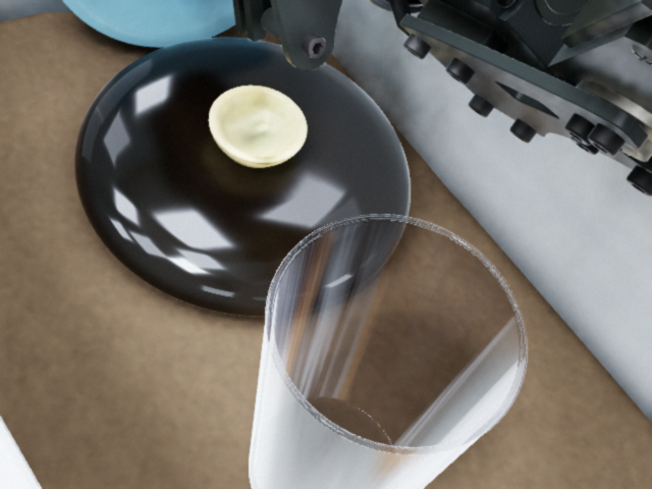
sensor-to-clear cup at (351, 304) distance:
20.6 cm
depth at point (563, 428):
24.7 cm
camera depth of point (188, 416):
23.3 cm
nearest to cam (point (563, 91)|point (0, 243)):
Point (563, 91)
